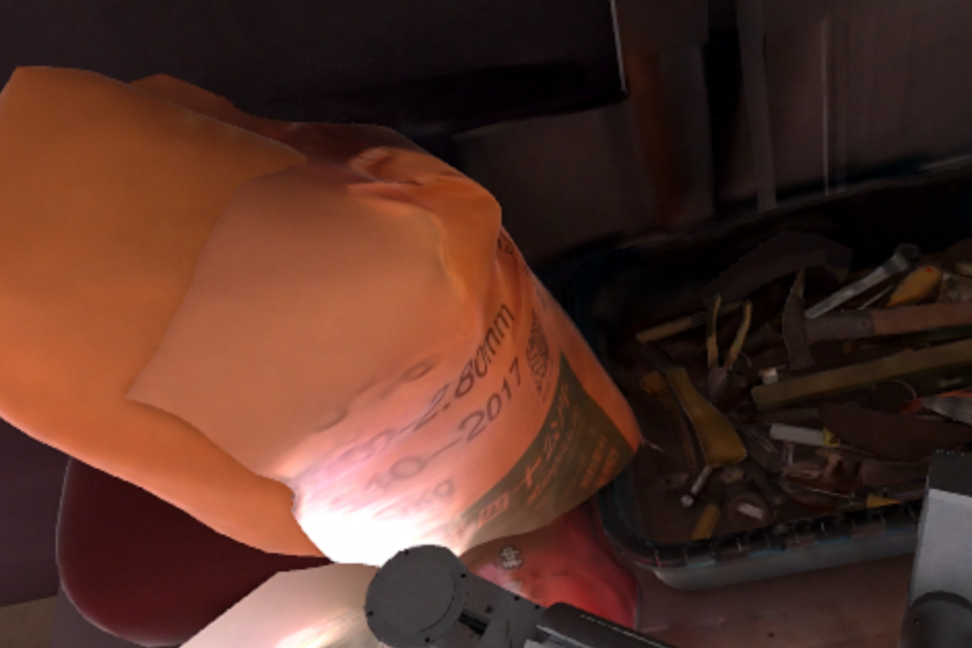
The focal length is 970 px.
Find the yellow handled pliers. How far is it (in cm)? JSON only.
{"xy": [717, 372], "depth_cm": 114.5}
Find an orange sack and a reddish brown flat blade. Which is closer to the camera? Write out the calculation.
Orange sack: at (337, 263), depth: about 71.2 cm
Reddish brown flat blade: at (915, 446), depth: about 100.8 cm
Compare the depths: 71.2 < 100.8
Answer: orange sack
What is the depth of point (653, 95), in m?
1.006
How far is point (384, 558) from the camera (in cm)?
83.9
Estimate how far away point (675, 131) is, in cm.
104.9
